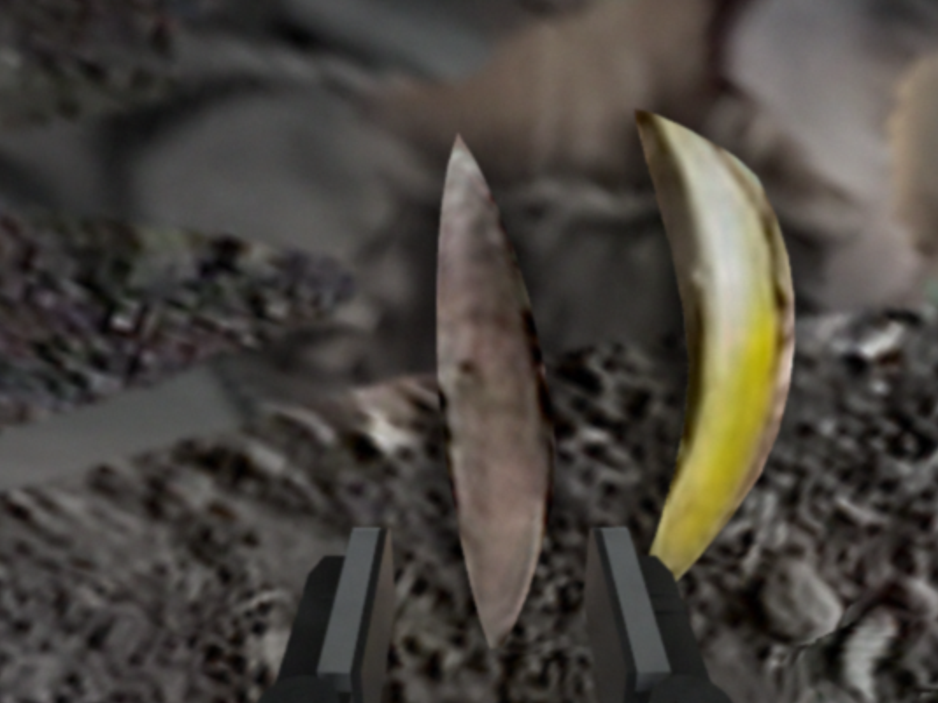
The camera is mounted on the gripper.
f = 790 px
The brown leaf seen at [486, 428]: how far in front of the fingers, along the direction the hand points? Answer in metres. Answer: 0.042
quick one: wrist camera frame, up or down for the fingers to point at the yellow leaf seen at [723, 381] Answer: up
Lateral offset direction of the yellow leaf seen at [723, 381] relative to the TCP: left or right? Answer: right
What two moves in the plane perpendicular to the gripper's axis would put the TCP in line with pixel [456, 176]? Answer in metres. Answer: left 0.006 / up 0.069
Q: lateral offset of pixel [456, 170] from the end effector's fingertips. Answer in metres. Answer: left 0.006
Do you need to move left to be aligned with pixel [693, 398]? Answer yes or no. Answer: No
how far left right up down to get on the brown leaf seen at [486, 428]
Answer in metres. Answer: left 0.000 / up 0.009
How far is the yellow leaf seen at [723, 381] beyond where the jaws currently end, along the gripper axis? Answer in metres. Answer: 0.040
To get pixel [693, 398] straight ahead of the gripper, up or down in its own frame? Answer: up
